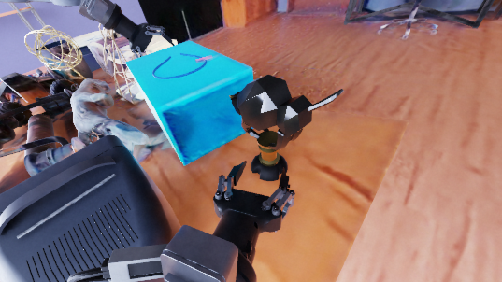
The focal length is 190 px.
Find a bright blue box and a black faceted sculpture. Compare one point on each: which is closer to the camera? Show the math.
Bright blue box: at (213, 124), depth ≈ 41.9 cm
Black faceted sculpture: at (271, 95), depth ≈ 25.2 cm
Compare the depths: 25.2 < 41.9
Closer: black faceted sculpture
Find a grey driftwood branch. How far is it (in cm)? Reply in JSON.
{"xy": [89, 110], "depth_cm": 53.5}
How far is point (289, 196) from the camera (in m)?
0.24
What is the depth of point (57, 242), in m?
0.21
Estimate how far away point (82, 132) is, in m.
0.52
